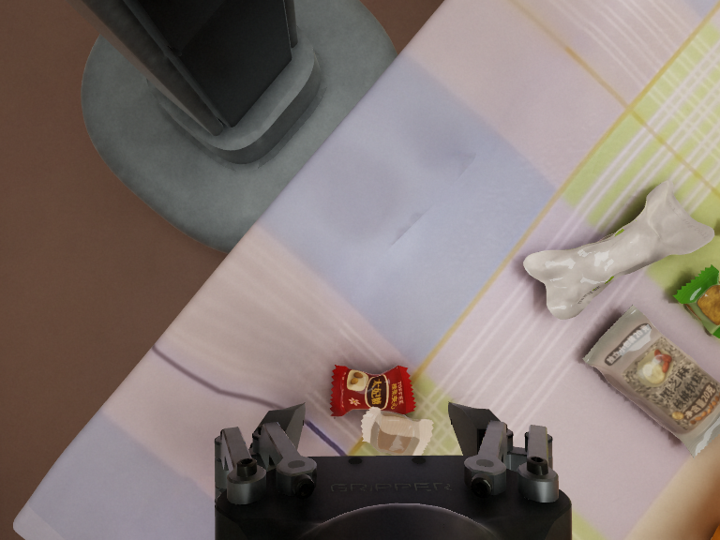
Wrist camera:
Euclidean distance the red wrapped candy seen at (356, 385) to the surface at (449, 180) - 0.137 meters.
range the brown candy seen at (386, 424) to the grey snack packet seen at (671, 397) - 0.162 meters.
sensor-to-grey snack packet seen at (671, 397) distance - 0.231 meters.
camera depth of the brown candy seen at (386, 424) - 0.237 meters.
viewer distance to the surface at (499, 455) - 0.120 meters.
range to the white snack pack seen at (667, 226) - 0.247 meters.
extra depth of the surface at (142, 164) over the red wrapped candy seen at (356, 385) - 0.492 meters.
the surface at (529, 260) z distance from camera - 0.236 meters.
